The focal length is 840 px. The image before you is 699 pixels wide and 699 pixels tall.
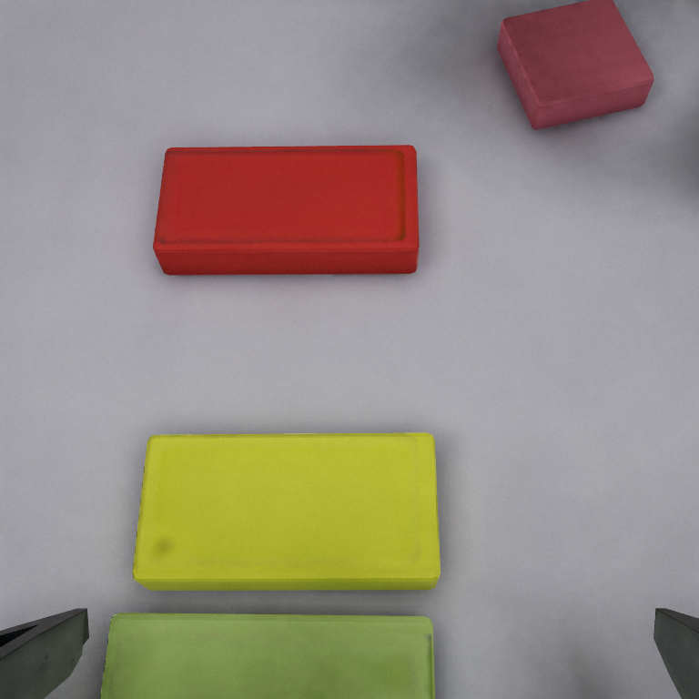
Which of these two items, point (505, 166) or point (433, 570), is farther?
point (505, 166)

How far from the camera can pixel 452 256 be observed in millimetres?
206

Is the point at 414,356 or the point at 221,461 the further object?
the point at 414,356

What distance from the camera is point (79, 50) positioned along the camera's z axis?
239mm

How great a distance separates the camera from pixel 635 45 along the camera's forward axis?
0.219 m

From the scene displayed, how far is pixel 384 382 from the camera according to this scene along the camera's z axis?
192 millimetres

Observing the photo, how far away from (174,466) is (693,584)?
0.357ft

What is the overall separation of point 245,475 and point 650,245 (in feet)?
0.373

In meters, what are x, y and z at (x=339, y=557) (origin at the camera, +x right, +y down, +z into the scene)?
(-0.002, 0.040, 0.162)

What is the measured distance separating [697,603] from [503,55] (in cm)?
14.7

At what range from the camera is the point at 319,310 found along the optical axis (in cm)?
20.0

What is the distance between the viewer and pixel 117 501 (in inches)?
7.14

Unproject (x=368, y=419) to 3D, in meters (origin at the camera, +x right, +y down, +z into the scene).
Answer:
(0.004, 0.016, 0.188)

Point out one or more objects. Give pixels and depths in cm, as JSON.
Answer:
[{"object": "small pink block", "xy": [562, 45], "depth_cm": 21.9}, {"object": "red block", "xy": [319, 185], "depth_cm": 20.0}, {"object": "yellow block", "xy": [343, 497], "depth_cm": 16.7}]

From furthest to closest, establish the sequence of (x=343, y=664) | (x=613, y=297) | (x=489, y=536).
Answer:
(x=613, y=297), (x=489, y=536), (x=343, y=664)

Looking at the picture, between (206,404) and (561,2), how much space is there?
155 millimetres

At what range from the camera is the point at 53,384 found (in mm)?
194

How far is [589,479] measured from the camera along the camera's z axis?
0.180m
